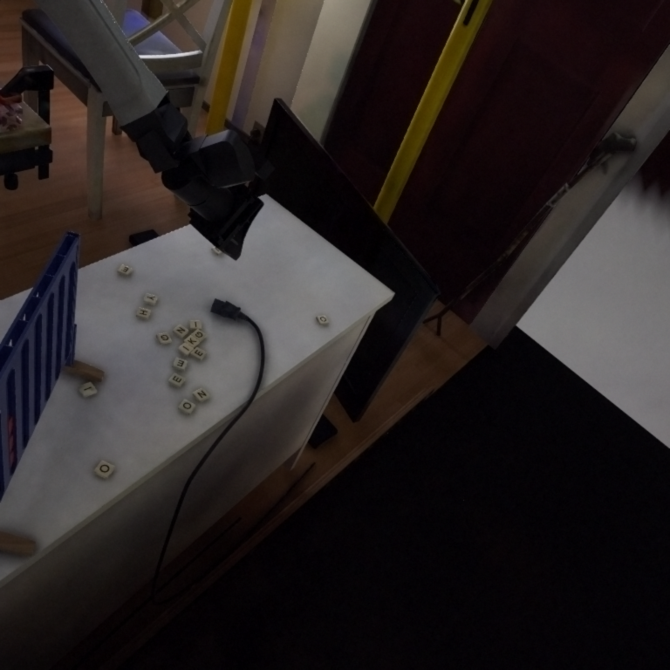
As for the blue slatted rack at column 54, row 306 and the black power cable at column 216, row 307, the farther away is the black power cable.
The surface at column 341, row 629 appears at a camera distance of 1.4 m.
The distance between the lens and the surface at column 607, row 66 is 1.7 m.
The surface at column 338, row 283 has a depth from the camera of 1.2 m.
The distance between the lens and the surface at column 388, row 12 is 2.0 m.
Between the surface at column 227, row 650 and the surface at column 394, row 102, the one that lies farther from the camera is the surface at column 394, row 102.
From the lens, the surface at column 8, row 591 is about 0.7 m away.
